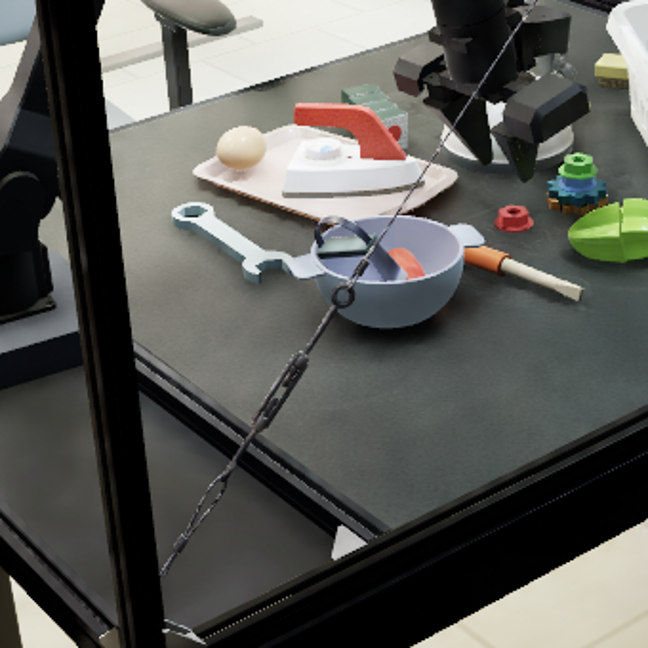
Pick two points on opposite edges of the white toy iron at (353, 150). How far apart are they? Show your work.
Physical span: about 8.2 cm
Endpoints: (353, 104), (353, 195)
Apparent span = 195 - 104 = 91 px
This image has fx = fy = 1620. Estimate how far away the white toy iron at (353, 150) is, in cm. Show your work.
Distance from the camera = focal length * physical span / apparent span = 1620 * 8.2 / 91 = 146.0 cm
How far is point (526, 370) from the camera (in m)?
1.210
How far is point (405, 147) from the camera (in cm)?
157.5
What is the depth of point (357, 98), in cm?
160.0
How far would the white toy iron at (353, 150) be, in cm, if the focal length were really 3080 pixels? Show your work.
Distance from the camera = focal length * physical span / apparent span = 3080 * 8.2 / 91 = 277.5 cm
